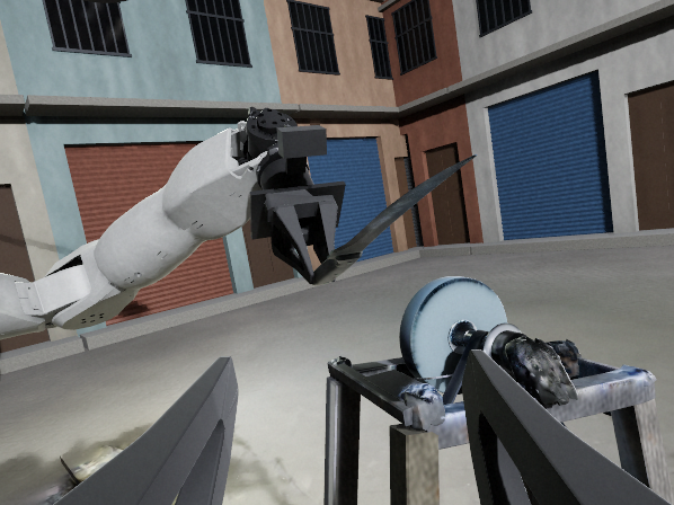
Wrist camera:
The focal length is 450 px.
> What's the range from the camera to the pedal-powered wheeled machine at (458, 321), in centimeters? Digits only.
43.5
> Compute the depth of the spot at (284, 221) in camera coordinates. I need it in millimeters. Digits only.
445
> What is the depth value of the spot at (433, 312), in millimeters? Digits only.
427
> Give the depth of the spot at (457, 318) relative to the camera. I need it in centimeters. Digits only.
43.7
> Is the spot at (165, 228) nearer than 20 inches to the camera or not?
No.
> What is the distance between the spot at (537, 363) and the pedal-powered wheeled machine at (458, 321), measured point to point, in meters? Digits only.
0.109
